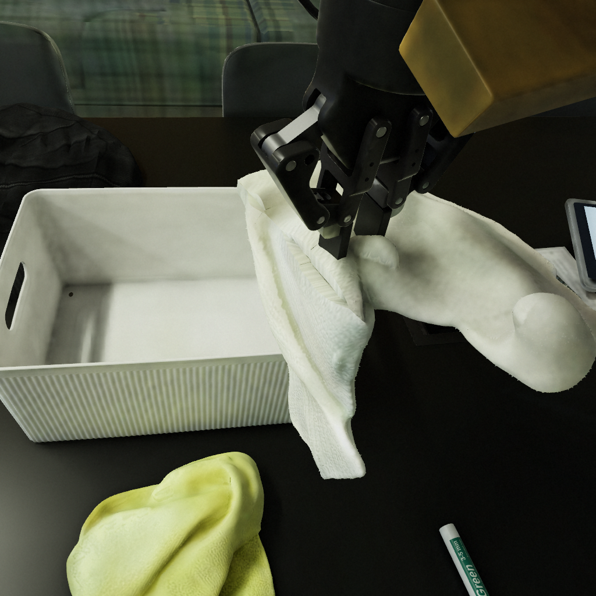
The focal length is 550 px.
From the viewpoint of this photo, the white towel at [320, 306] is 327 mm away.
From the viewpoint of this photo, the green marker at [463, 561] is 570 mm away.
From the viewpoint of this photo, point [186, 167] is 1066 mm away.
